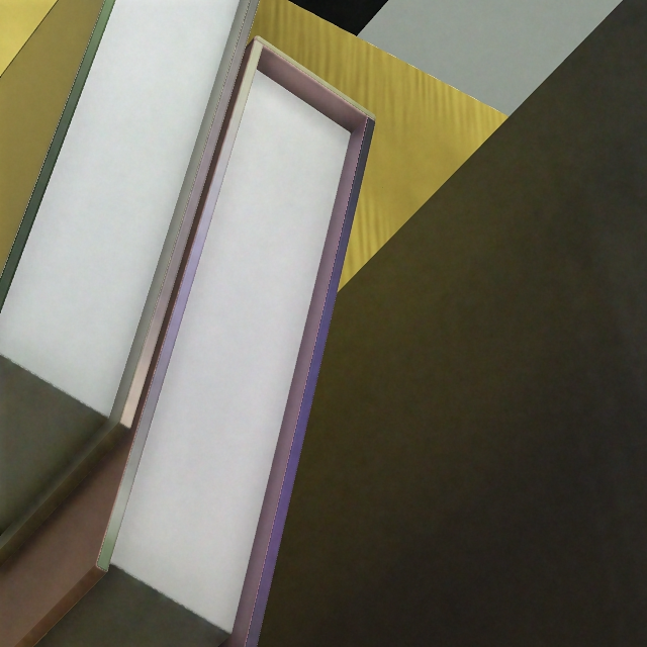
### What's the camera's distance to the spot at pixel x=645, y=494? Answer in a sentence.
Along the camera's viewing axis, the spot at pixel x=645, y=494 is 42.6 centimetres out.

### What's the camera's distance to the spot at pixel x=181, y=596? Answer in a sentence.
Along the camera's viewing axis, the spot at pixel x=181, y=596 is 39.2 centimetres out.

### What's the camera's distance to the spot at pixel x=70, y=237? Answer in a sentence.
Along the camera's viewing axis, the spot at pixel x=70, y=237 is 43.1 centimetres out.

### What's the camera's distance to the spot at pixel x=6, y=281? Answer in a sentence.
Along the camera's viewing axis, the spot at pixel x=6, y=281 is 40.4 centimetres out.

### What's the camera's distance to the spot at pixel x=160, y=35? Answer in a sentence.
Along the camera's viewing axis, the spot at pixel x=160, y=35 is 48.7 centimetres out.

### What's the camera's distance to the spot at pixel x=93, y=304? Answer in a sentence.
Along the camera's viewing axis, the spot at pixel x=93, y=304 is 42.3 centimetres out.

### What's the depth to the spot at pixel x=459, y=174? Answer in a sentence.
Along the camera's viewing axis, the spot at pixel x=459, y=174 is 53.9 centimetres out.

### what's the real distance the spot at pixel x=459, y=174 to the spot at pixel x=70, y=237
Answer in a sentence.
Taking depth into account, the spot at pixel x=459, y=174 and the spot at pixel x=70, y=237 are 13.5 centimetres apart.

